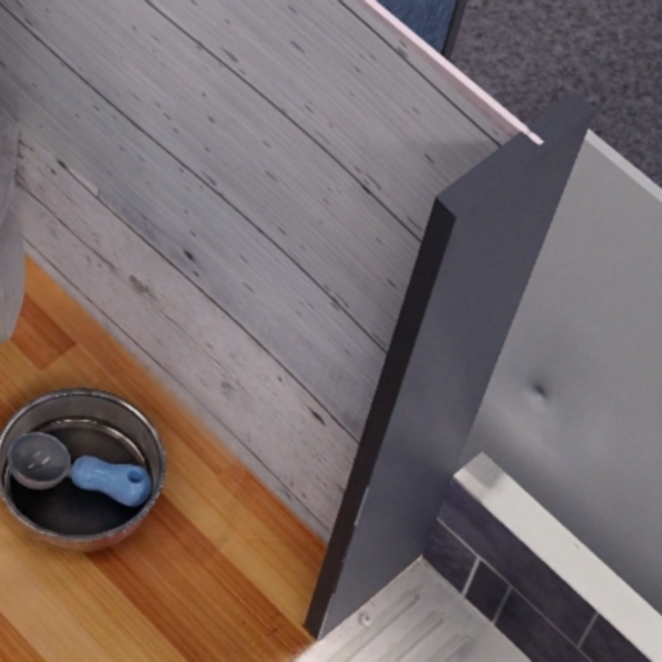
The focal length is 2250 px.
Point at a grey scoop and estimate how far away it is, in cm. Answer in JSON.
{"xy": [26, 451], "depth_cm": 130.1}
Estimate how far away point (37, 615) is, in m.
1.256
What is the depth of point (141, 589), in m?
1.268
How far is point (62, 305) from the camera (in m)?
1.366
